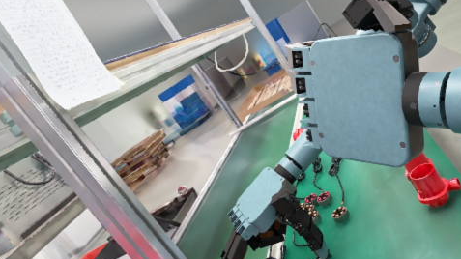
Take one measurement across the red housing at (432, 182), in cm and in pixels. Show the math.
Real size ~ 7.2 cm
Edges: (418, 166), (447, 199)
Apparent size = sqrt((447 - 418)**2 + (199 - 166)**2) = 44 px
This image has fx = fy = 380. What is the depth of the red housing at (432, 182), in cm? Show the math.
Distance from the camera = focal length * real size / apparent size = 380 * 7.2 / 44 = 62.2 cm
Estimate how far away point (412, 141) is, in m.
0.30
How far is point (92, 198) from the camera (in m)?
0.48
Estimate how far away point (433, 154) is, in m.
0.82
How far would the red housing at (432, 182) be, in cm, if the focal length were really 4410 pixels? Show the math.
Distance from the camera = focal length * real size / apparent size = 4410 * 7.2 / 44 = 721.6 cm
